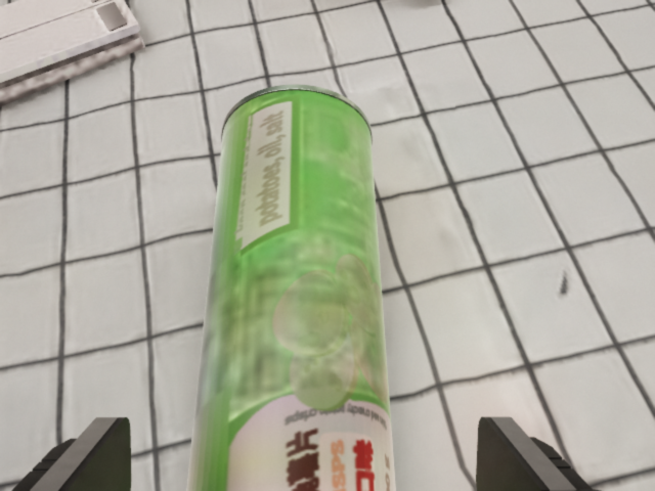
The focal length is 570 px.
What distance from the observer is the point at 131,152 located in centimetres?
29.6

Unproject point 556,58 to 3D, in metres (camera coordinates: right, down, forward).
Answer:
(0.127, -0.104, 0.316)

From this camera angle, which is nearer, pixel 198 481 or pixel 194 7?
pixel 198 481

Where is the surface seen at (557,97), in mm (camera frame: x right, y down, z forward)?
(122, -78, 302)

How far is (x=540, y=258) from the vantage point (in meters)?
0.256

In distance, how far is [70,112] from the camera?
0.318 m

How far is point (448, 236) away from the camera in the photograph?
0.265 metres

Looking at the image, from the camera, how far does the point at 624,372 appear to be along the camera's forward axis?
0.227m

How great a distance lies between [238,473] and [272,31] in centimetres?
26.5

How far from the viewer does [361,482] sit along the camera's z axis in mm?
159

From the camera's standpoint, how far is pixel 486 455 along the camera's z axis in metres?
0.135

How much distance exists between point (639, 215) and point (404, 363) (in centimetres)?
13.1

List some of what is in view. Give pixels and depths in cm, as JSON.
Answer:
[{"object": "green chip can", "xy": [306, 288], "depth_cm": 18.2}]

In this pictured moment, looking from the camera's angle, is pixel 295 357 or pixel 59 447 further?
pixel 295 357

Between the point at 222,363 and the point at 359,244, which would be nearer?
the point at 222,363

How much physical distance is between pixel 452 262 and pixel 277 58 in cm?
16.0

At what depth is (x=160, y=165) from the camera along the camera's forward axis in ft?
0.954

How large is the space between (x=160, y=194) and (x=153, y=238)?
25mm
